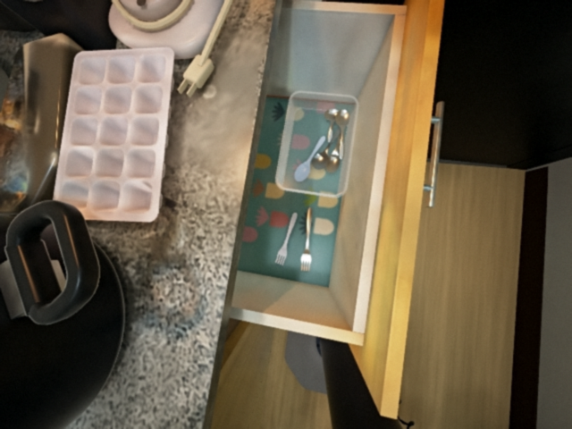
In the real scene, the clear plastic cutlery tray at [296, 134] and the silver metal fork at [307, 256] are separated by 355 mm, point to point.
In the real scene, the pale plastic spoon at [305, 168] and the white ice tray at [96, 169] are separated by 446 mm, point to point.
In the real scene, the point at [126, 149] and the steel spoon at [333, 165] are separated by 469 mm, point to point.
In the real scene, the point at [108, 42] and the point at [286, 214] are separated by 443 mm, point to point.
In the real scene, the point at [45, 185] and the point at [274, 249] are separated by 433 mm, point to point.
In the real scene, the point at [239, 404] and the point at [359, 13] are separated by 782 mm, point to point.
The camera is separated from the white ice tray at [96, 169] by 209 mm.
